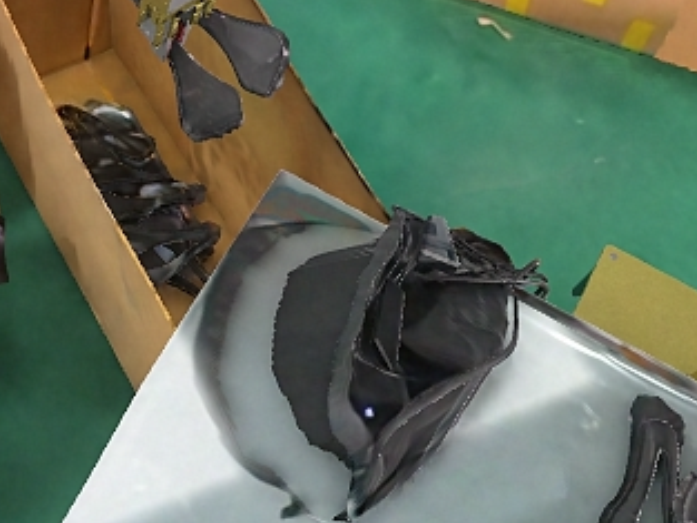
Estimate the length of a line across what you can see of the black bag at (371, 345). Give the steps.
Real size ≈ 20.1 cm
Edges: (287, 281), (460, 414)
Apparent size = sqrt((460 - 287)^2 + (414 - 281)^2) = 218 px
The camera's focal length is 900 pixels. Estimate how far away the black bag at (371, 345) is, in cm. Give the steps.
Depth = focal length * real size / apparent size = 900 * 20.1 / 218 = 83.0 cm
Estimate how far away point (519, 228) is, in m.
1.834
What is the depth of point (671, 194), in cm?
190.1
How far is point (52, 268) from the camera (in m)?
1.701
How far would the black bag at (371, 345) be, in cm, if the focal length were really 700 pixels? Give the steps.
Depth = focal length * real size / apparent size = 700 * 20.1 / 218 = 64.5 cm
